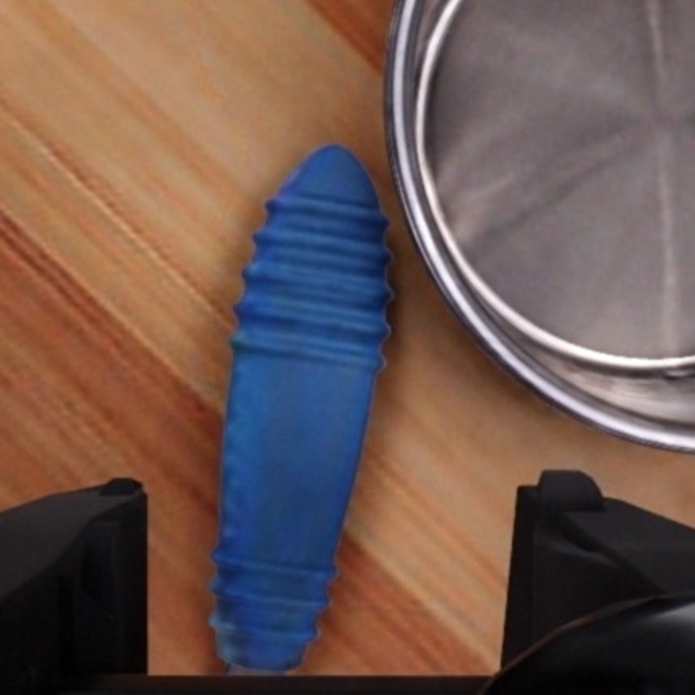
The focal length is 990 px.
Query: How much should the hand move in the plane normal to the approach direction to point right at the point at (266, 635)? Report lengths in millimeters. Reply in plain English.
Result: Aligning the claw with the point at (266, 635) in the tool frame takes 10 mm to the left and 21 mm down.
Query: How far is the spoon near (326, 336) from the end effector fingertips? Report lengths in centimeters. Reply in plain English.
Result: Right now, the spoon near (326, 336) is 4.4 cm from the gripper tips.
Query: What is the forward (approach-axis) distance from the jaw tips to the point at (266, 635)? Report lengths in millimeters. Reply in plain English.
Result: Projected onto the approach axis, the distance from the fingertips to the point at (266, 635) comes to 36 mm.
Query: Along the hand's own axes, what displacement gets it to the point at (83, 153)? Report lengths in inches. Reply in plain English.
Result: In the end effector's own frame, reaching the point at (83, 153) takes a move of 1.6 in to the left, 2.2 in up and 1.9 in forward.
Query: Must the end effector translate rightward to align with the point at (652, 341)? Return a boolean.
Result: true
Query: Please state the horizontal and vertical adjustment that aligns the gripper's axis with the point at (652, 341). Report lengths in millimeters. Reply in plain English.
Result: The sideways and vertical offset from the gripper's axis to the point at (652, 341) is 55 mm to the right and 25 mm up.
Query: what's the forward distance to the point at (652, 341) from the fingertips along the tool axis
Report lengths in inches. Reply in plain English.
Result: Projected onto the approach axis, the distance from the fingertips to the point at (652, 341) comes to 2.0 in.
